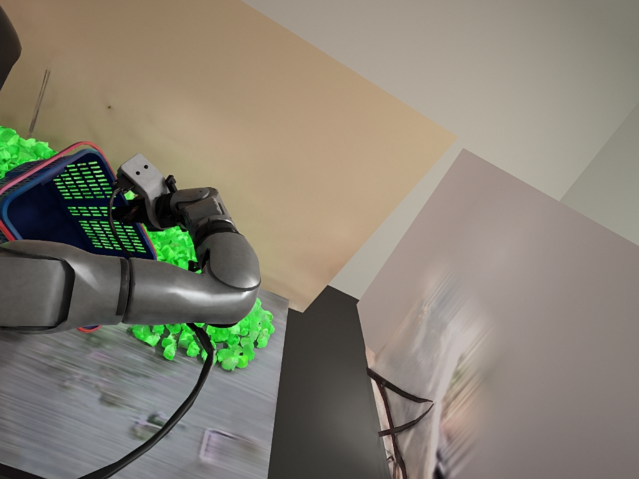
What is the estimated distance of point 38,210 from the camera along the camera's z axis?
2.310 ft

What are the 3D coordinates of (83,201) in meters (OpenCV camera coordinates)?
(-0.397, -0.064, 0.715)

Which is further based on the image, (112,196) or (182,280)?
(112,196)

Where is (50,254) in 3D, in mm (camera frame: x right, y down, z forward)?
(-230, 13, 363)

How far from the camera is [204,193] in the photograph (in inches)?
24.34

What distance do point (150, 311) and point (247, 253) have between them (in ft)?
0.453

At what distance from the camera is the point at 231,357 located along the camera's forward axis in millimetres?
881

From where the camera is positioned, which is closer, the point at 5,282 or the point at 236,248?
the point at 5,282

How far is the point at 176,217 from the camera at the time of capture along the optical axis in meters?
0.636

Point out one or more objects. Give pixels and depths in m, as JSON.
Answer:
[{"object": "blue basket", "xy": [39, 195], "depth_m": 0.704}]

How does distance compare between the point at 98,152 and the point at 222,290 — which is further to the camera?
the point at 98,152

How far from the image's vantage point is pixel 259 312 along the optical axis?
108.9 cm

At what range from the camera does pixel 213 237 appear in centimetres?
52.0

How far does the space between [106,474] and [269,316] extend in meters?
0.832

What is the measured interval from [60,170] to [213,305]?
0.326m

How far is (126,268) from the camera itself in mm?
403

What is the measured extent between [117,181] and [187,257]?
386 millimetres

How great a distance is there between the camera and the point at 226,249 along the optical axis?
19.84 inches
